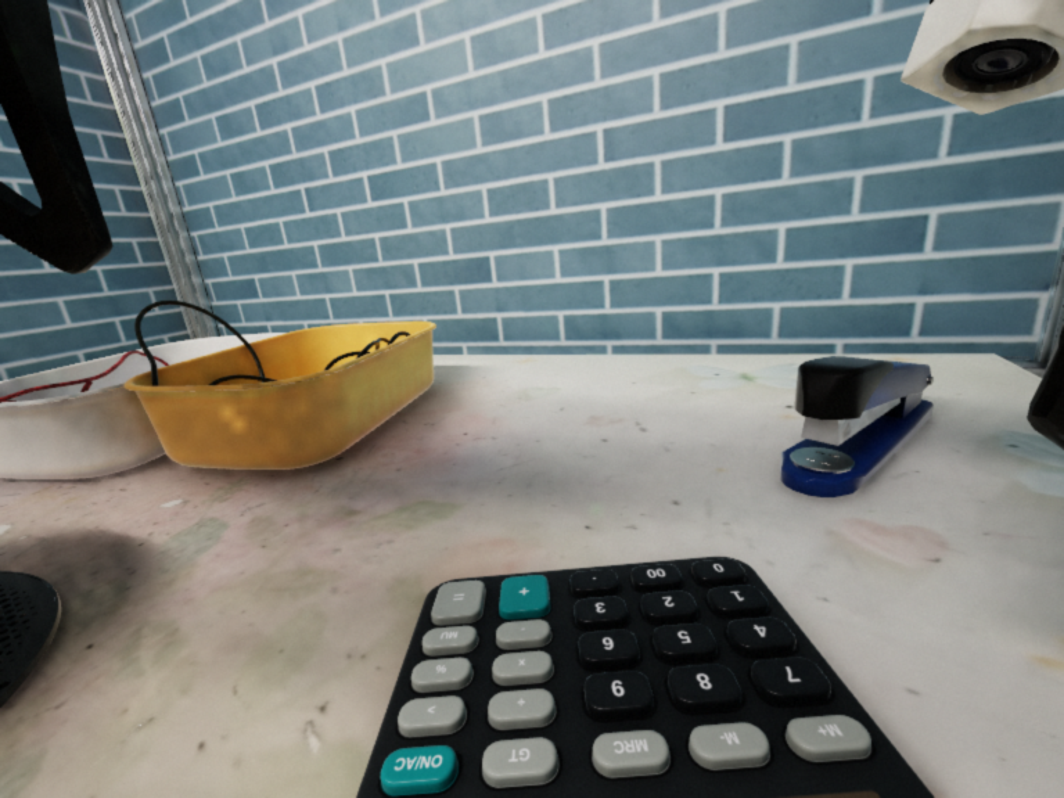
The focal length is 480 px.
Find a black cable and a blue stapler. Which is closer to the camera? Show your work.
Black cable: pixel (146, 351), depth ≈ 35.4 cm
Blue stapler: pixel (866, 401), depth ≈ 23.3 cm
Comparison: 23.3 < 35.4
Answer: blue stapler
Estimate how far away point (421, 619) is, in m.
0.16
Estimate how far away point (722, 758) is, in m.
0.10
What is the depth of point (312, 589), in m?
0.20
